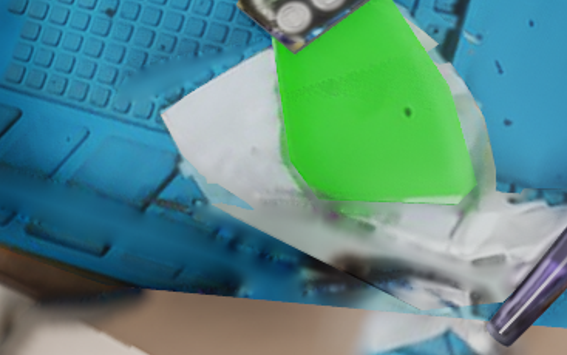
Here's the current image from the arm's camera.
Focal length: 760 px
what depth is the white sheet at pixel (238, 110) at
Answer:
approx. 24.7 cm
What is the distance between the camera and point (308, 206)?
Answer:
approx. 24.0 cm
50 cm — is point (348, 162) closer than that to the camera?
Answer:
yes
How far is point (320, 196) located from the white sheet at pixel (238, 110)?
Answer:
approx. 4.0 cm
i need the depth for the green plastic scraper at pixel (365, 118)
Answer:
approx. 23.9 cm
Need depth of point (320, 196) from the camera.
Answer:
approx. 23.6 cm
